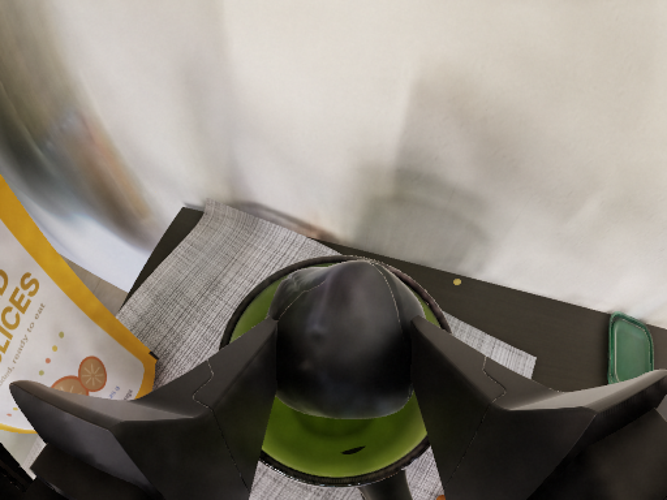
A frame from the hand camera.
The picture puts the spot at pixel column 476, row 279 at a depth of 23.7 centimeters.
Depth comparison of the spot at pixel column 20, row 302 and the spot at pixel column 90, row 310: the farther is the spot at pixel column 90, row 310.
Between the spot at pixel column 515, row 447 and the spot at pixel column 304, row 451, the object deeper in the scene is the spot at pixel column 304, row 451.
